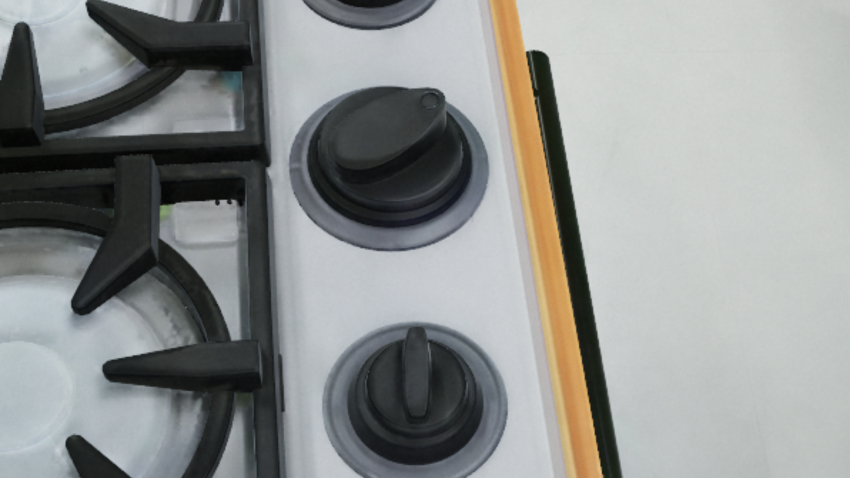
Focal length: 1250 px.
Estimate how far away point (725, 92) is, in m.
1.176
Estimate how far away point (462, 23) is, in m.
0.413
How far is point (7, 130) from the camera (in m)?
0.349
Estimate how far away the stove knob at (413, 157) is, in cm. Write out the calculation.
Real size ≈ 4.9 cm
Edge pixels: (306, 157), (472, 157)
Size in pixels = 472 - 306 = 166 px
Depth = focal length × real size / size in pixels = 1250 × 4.9 / 166 = 36.9 cm
